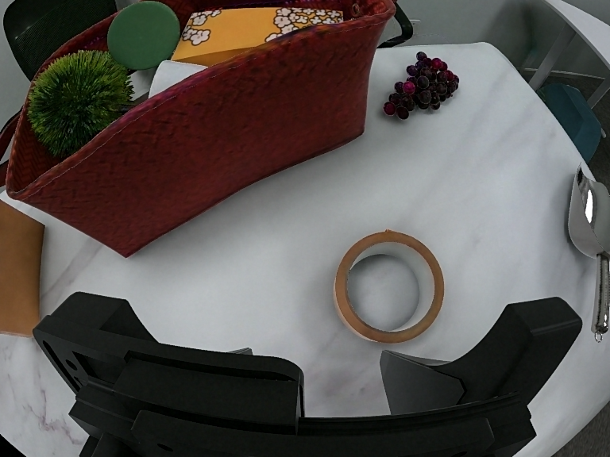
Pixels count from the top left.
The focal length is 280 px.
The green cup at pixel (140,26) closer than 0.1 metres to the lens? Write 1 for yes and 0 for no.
0
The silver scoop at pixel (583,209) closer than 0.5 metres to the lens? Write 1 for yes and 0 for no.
1
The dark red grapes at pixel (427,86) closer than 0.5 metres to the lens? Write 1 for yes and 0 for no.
1
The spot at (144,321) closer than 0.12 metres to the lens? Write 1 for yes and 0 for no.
0
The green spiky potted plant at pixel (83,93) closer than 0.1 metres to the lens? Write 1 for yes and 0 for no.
0
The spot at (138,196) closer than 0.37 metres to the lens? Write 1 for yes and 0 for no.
1
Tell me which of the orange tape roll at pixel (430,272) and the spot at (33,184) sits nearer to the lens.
the spot at (33,184)
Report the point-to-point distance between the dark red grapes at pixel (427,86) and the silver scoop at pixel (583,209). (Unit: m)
0.247 metres
